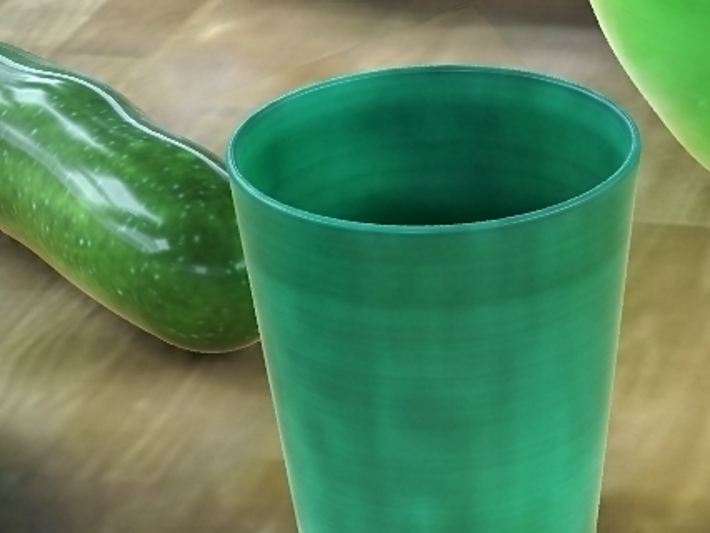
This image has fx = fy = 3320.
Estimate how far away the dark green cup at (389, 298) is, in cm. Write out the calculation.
True span ≈ 6.6 cm
Edge pixels: (253, 298), (622, 298)
Span in pixels = 622 − 253 = 369 px
Distance from the camera = focal length × true span / span in pixels = 3320 × 6.6 / 369 = 59.4 cm
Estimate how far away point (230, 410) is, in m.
0.686
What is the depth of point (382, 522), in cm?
59.9
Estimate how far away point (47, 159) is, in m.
0.721
